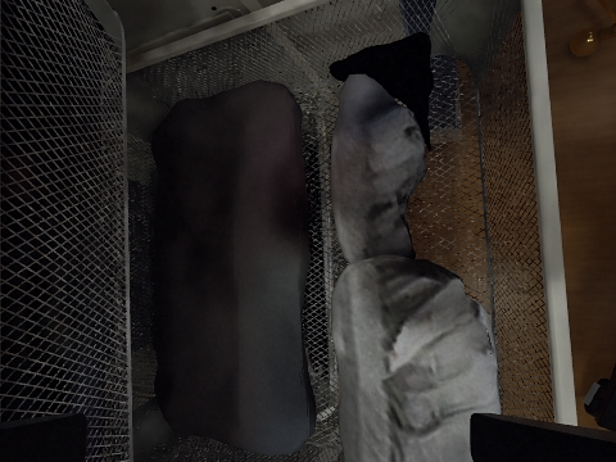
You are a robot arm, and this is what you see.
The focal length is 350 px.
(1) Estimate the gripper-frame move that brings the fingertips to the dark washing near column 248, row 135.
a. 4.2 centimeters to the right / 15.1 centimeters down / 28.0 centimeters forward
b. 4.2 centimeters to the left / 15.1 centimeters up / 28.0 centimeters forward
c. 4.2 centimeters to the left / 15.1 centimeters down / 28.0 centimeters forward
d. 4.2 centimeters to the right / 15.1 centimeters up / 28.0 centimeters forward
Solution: b
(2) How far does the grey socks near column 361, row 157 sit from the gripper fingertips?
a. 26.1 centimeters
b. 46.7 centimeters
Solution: a
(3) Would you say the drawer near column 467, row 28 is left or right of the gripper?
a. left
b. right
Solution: b
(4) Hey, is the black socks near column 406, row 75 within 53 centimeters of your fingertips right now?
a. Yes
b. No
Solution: a
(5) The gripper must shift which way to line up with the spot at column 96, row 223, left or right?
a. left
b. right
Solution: a
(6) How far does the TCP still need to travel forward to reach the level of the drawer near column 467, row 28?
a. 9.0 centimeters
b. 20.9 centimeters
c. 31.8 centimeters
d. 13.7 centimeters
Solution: b
